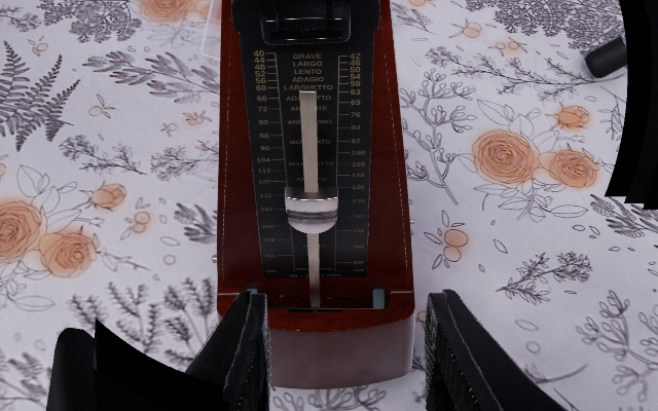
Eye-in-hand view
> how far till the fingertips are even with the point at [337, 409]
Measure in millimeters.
86 mm.
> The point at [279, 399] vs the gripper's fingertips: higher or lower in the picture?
Lower.
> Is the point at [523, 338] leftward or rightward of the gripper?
Right.
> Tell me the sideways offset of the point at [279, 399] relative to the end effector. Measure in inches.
Left by 1.1 in.
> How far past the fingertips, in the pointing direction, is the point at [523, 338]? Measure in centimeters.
11.7 cm.
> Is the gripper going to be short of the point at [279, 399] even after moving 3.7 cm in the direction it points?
Yes.
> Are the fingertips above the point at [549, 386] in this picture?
Yes.
